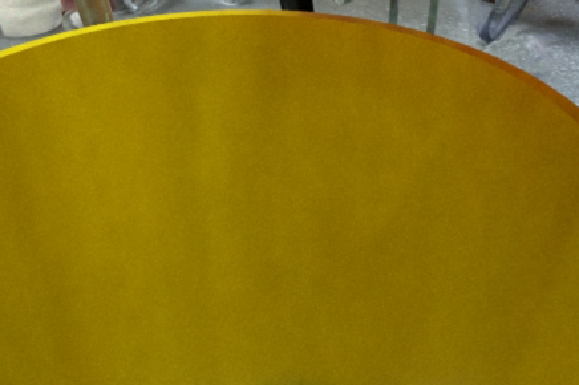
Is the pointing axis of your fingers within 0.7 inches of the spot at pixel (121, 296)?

No.

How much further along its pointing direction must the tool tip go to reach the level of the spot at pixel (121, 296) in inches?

1 inch.

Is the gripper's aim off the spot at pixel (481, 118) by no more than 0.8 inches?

No.

